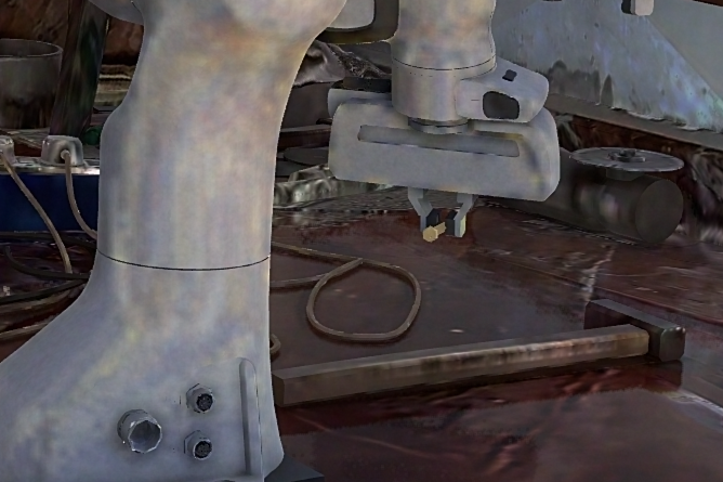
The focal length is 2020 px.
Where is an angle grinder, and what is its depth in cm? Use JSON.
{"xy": [628, 192], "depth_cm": 207.9}
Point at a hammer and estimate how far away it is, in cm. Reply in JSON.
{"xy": [443, 365], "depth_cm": 153.9}
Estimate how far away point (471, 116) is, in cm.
169.1
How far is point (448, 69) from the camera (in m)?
1.676
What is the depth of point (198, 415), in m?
1.248
